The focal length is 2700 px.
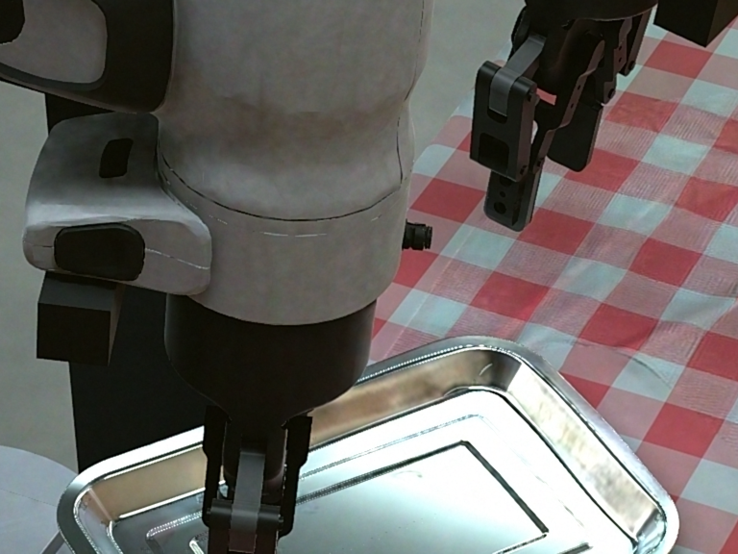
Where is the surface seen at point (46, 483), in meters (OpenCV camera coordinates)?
(-0.188, 0.120, 1.576)

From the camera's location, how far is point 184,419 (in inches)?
64.10

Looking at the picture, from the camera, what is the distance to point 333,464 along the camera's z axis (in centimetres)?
125.2

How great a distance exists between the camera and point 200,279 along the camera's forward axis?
35.92 inches

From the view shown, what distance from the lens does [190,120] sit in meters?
0.887

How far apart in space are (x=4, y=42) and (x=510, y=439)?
1.477 ft

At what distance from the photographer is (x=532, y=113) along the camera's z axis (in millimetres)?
1174

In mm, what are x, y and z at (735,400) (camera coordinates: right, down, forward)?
(176, 59, 1292)

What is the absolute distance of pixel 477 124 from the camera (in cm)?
118.3

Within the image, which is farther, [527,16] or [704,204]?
[704,204]

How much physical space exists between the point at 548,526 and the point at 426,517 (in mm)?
55

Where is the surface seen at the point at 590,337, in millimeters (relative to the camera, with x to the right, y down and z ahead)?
(109, 30, 1331)

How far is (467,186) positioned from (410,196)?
0.032 metres

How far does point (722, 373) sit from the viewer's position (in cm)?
130.8

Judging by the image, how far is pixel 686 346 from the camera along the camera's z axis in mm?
1325

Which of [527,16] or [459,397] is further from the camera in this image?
[459,397]

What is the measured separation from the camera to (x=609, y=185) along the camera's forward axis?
1434mm

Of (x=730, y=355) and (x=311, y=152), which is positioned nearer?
(x=311, y=152)

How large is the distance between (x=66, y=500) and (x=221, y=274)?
328mm

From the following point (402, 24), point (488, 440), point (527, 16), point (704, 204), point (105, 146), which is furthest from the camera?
point (704, 204)

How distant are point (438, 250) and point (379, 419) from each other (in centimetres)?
14.1

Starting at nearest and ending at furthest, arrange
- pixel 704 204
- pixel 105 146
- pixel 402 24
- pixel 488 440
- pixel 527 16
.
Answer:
pixel 402 24 → pixel 105 146 → pixel 527 16 → pixel 488 440 → pixel 704 204
